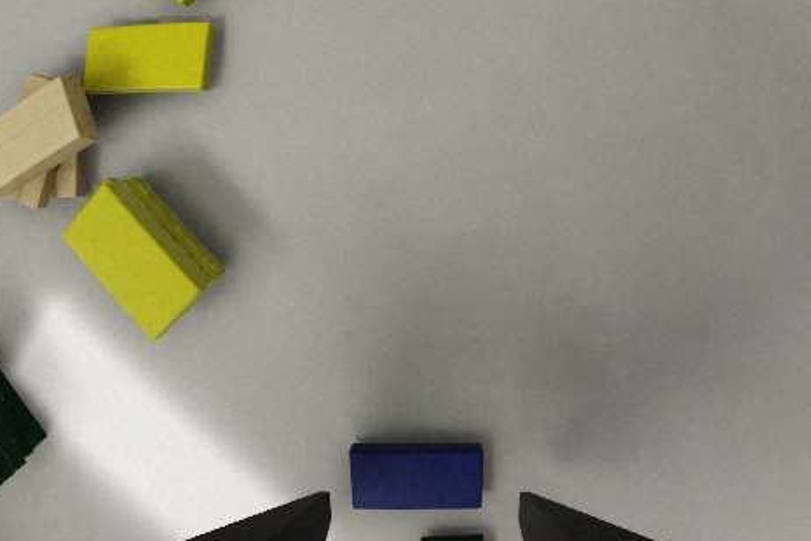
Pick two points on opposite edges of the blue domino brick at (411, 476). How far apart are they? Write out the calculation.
Actual span ≈ 4.2 cm
Endpoints: (350, 476), (482, 476)
Span in pixels = 482 - 350 = 132 px
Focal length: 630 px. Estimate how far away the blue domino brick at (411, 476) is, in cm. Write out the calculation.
Depth = focal length × actual span / span in pixels = 630 × 4.2 / 132 = 20.0 cm
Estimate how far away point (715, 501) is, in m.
0.210
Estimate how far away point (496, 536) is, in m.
0.213
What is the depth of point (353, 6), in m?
0.167
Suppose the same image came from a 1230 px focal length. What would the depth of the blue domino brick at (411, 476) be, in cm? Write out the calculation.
Depth = focal length × actual span / span in pixels = 1230 × 4.2 / 132 = 39.1 cm
